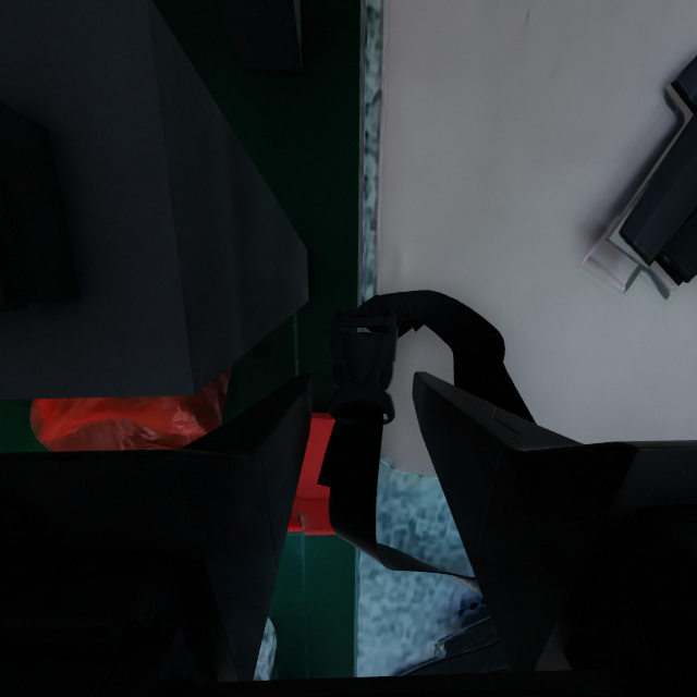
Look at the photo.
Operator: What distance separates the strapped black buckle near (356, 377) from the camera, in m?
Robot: approx. 0.109 metres
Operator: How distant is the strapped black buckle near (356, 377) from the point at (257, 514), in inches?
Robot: approx. 2.4 inches
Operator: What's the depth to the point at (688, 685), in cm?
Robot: approx. 3.0 centimetres
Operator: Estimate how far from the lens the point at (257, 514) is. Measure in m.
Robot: approx. 0.056 metres
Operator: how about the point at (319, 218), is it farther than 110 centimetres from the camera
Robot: no
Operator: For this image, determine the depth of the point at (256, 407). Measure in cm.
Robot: approx. 7.4 centimetres
